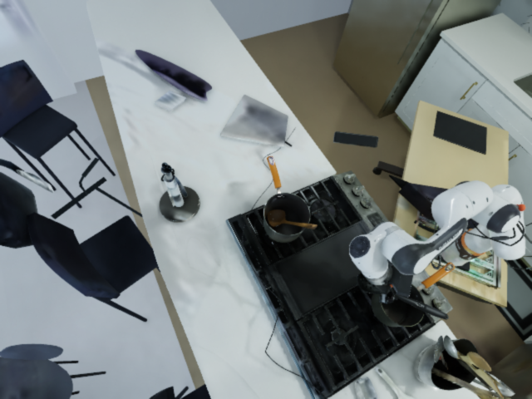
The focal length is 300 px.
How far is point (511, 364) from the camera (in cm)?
179.9
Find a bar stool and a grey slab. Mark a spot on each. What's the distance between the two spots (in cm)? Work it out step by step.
Bar stool: at (49, 140), depth ≈ 177.0 cm
Grey slab: at (244, 127), depth ≈ 159.0 cm
Gap across the image ≈ 115.5 cm
Depth gap = 177.0 − 159.0 = 18.0 cm
Distance = √(gap across the image² + depth gap²) = √(115.5² + 18.0²) = 116.9 cm
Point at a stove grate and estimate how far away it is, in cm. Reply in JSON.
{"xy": [334, 387], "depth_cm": 105.8}
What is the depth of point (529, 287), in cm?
228.1
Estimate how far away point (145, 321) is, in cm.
196.1
